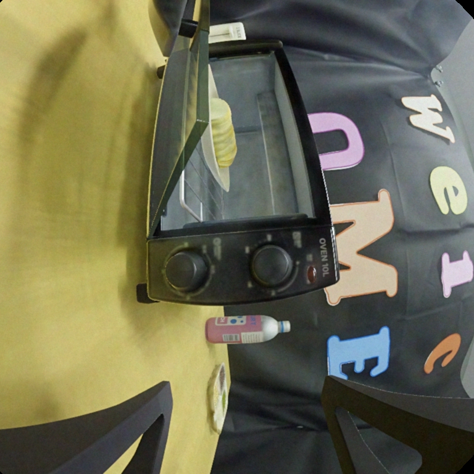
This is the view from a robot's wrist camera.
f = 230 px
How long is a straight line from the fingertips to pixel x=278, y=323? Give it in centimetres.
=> ~44.3 centimetres
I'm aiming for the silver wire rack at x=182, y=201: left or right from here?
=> left
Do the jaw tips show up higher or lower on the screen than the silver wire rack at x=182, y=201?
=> lower
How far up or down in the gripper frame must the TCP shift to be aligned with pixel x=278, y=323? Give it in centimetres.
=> down by 15.0 centimetres
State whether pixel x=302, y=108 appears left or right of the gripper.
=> right
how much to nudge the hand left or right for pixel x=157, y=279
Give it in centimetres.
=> left by 7.4 centimetres
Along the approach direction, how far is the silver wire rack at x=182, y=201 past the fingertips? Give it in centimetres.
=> ~8.8 centimetres
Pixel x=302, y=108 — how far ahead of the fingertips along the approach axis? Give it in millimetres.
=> ~156 millimetres
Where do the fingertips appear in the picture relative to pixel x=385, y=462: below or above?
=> above
